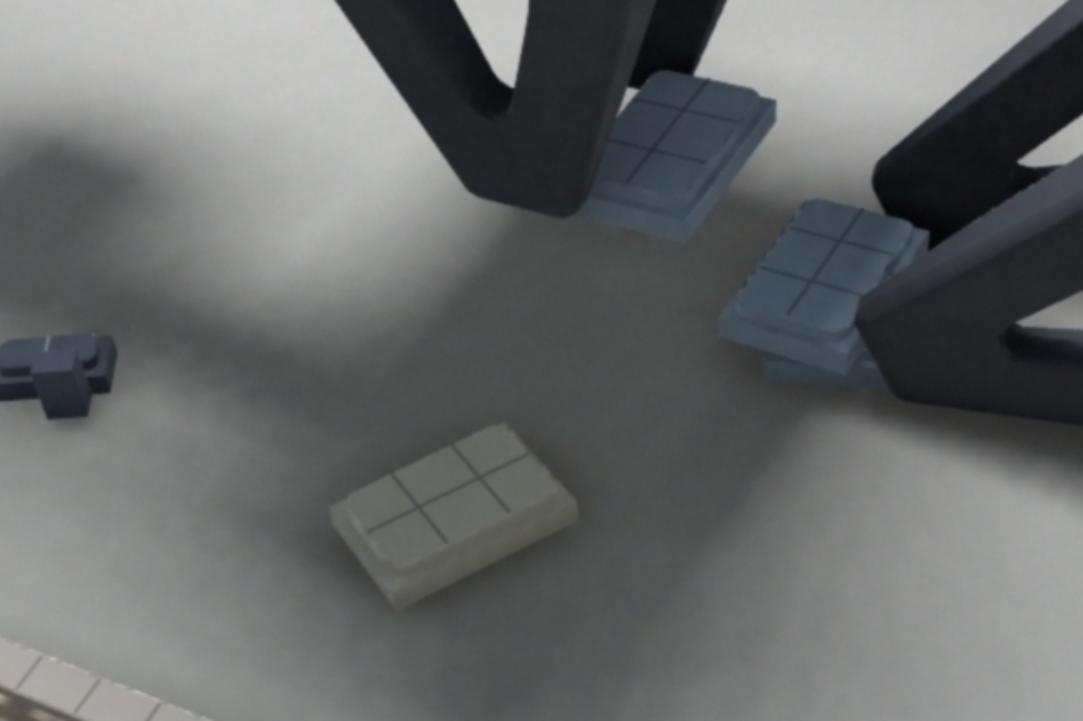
the small beige-grey plate seen at (x=450, y=510) max extent - 2.4 cm.
depth at the long taupe bar seen at (x=83, y=702) - 19.4 cm.
3D dist the long taupe bar seen at (x=83, y=702) to the blue-grey plate seen at (x=679, y=114) - 9.5 cm.
